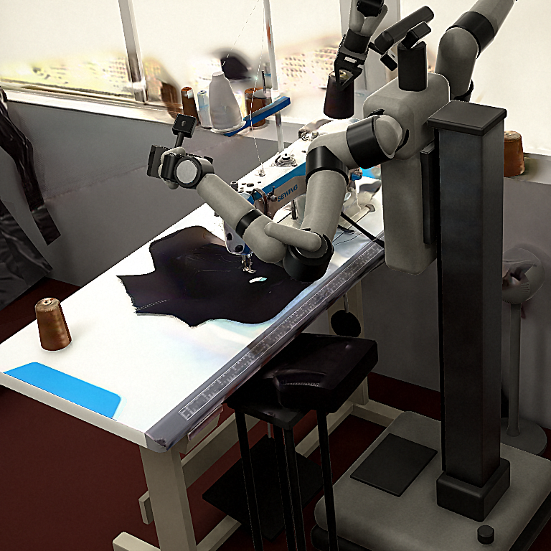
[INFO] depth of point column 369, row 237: 272 centimetres
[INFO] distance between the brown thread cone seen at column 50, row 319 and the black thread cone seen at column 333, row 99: 84 centimetres
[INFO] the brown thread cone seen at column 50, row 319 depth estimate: 242 centimetres
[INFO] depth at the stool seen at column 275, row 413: 243 centimetres
